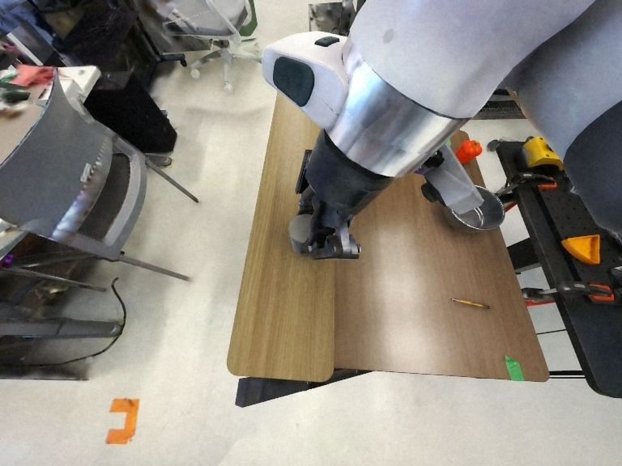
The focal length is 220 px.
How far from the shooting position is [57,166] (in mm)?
643

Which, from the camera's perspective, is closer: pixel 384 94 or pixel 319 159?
pixel 384 94

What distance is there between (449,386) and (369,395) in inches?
14.20

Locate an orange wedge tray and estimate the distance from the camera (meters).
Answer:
(589, 247), 0.464 meters

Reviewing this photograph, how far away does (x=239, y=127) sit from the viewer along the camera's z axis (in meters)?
1.672

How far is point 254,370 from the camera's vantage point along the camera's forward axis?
29.1cm

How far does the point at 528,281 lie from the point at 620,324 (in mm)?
915

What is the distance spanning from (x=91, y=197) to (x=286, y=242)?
78.5 cm

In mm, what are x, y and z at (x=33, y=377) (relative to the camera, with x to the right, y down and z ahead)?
(-1300, 678, 1009)

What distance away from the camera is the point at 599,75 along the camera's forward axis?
8.8 centimetres

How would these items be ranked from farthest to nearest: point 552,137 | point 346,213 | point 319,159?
point 346,213 > point 319,159 > point 552,137

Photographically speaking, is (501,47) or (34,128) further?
(34,128)

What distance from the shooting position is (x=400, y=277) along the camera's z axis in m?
0.466

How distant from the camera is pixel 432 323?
1.402 ft

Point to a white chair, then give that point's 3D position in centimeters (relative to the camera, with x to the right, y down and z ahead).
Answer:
(223,26), at (-61.6, -145.1, 151.0)

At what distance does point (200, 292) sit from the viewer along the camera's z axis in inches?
45.46

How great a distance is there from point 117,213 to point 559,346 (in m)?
2.012

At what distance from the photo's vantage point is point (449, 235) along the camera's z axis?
505 mm

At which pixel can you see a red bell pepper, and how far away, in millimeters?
[474, 150], 539 millimeters

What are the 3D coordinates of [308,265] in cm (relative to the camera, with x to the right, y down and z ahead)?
(-0.3, 5.3, 34.8)
